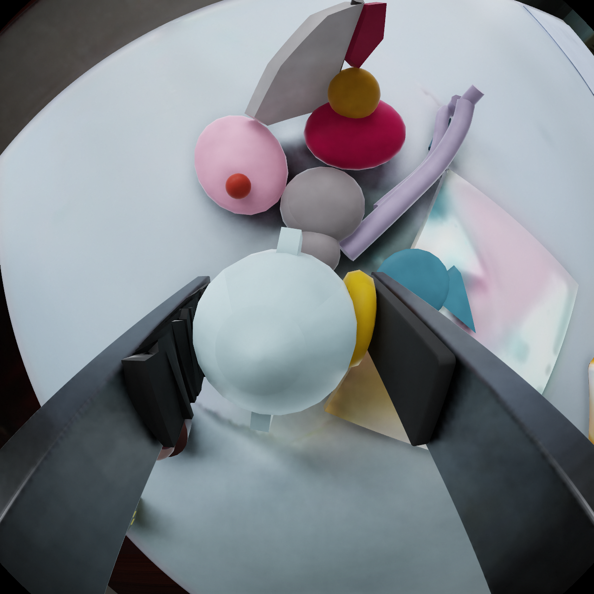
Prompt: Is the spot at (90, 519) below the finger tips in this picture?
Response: Yes

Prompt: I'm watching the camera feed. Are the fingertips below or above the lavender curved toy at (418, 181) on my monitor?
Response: Below

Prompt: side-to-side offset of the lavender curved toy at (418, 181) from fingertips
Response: Right by 5.6 cm

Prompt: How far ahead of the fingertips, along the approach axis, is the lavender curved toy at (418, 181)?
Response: 3.8 cm

